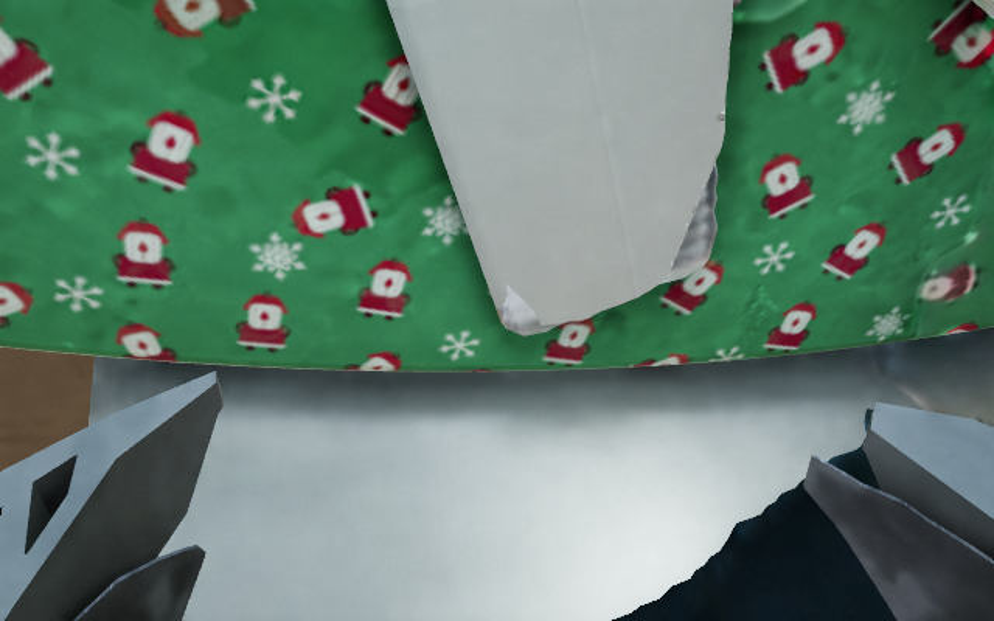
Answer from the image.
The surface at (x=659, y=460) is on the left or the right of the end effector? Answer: right
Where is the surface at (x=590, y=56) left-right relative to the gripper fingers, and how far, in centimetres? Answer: 1.8 right
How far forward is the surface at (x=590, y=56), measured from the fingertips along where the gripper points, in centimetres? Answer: 11.1
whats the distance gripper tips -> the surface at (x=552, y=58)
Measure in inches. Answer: 4.4
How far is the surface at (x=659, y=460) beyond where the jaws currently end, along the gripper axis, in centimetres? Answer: 13.0
